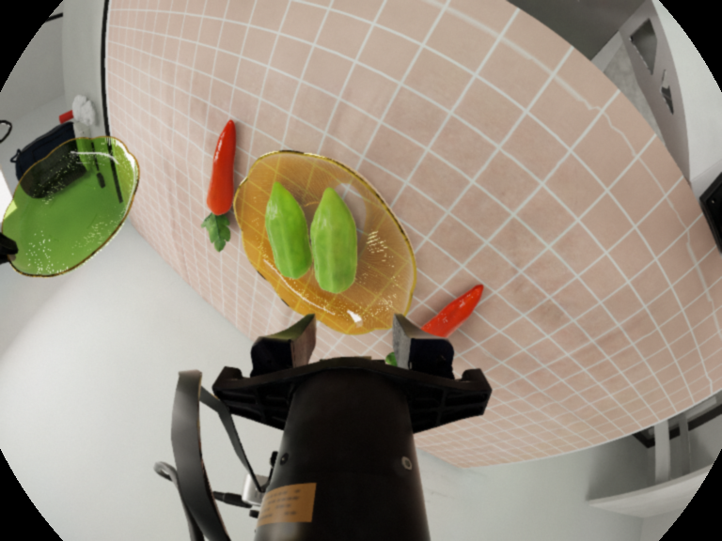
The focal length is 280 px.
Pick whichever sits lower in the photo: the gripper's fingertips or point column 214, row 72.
The gripper's fingertips.

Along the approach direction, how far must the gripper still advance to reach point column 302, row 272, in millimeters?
146 millimeters.

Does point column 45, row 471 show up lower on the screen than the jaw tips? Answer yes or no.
Yes.

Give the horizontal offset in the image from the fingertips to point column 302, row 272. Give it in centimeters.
Left 7.0 centimeters.

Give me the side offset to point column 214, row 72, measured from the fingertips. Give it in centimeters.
Left 17.7 centimeters.

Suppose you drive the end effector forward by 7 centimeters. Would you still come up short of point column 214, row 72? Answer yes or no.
Yes.

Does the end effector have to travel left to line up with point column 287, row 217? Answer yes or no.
Yes.

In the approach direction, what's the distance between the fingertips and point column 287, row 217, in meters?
0.113 meters.

